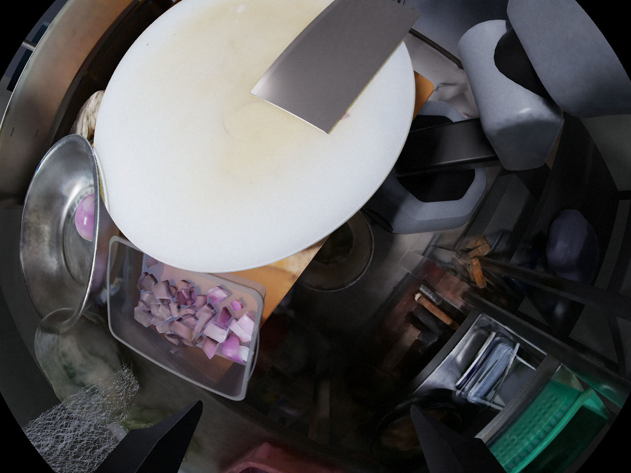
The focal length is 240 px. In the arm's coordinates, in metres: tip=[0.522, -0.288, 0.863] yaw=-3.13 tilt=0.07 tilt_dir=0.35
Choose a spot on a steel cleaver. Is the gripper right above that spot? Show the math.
Steel cleaver: at (360, 40)
Spot straight below the gripper: (328, 242)
Offset right in the picture ≈ 0.043 m
Offset up in the picture ≈ 0.271 m
Picture right, in the arm's axes = (cos(yaw), sin(yaw)) = (cos(-3.13), sin(-3.13)) = (-1.000, -0.012)
Picture up, in the arm's axes = (-sin(yaw), cos(yaw)) = (0.012, -1.000)
Move = offset right × picture right + offset up × picture up = 0.043 × (-1.000, -0.012) + 0.271 × (0.012, -1.000) = (-0.040, -0.272) m
Goal = tip + move = (0.522, -0.288) + (-0.040, -0.272) = (0.482, -0.560) m
Length of the move = √((-0.040)² + (-0.272)²) = 0.275 m
Lined up (within 0.02 m)? 0.275 ≥ 0.02, so no
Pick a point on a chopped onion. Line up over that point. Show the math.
Chopped onion: at (229, 346)
Spot straight below the gripper: (328, 242)
Offset right in the picture ≈ -0.135 m
Offset up in the picture ≈ -0.104 m
Picture right, in the arm's axes = (cos(yaw), sin(yaw)) = (cos(-3.13), sin(-3.13)) = (-1.000, -0.012)
Picture up, in the arm's axes = (-sin(yaw), cos(yaw)) = (0.012, -1.000)
Move = offset right × picture right + offset up × picture up = -0.135 × (-1.000, -0.012) + (-0.104) × (0.012, -1.000) = (0.134, 0.106) m
Goal = tip + move = (0.522, -0.288) + (0.134, 0.106) = (0.656, -0.182) m
Length of the move = √(0.134² + 0.106²) = 0.171 m
Lined up already (within 0.02 m)? 0.171 ≥ 0.02, so no
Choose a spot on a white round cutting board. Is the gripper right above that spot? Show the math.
White round cutting board: at (193, 196)
Spot straight below the gripper: (328, 242)
Offset right in the picture ≈ -0.126 m
Offset up in the picture ≈ 0.102 m
Picture right, in the arm's axes = (cos(yaw), sin(yaw)) = (cos(-3.13), sin(-3.13)) = (-1.000, -0.012)
Picture up, in the arm's axes = (-sin(yaw), cos(yaw)) = (0.012, -1.000)
Move = offset right × picture right + offset up × picture up = -0.126 × (-1.000, -0.012) + 0.102 × (0.012, -1.000) = (0.127, -0.100) m
Goal = tip + move = (0.522, -0.288) + (0.127, -0.100) = (0.649, -0.388) m
Length of the move = √(0.127² + (-0.100)²) = 0.162 m
Lined up (within 0.02 m)? 0.162 ≥ 0.02, so no
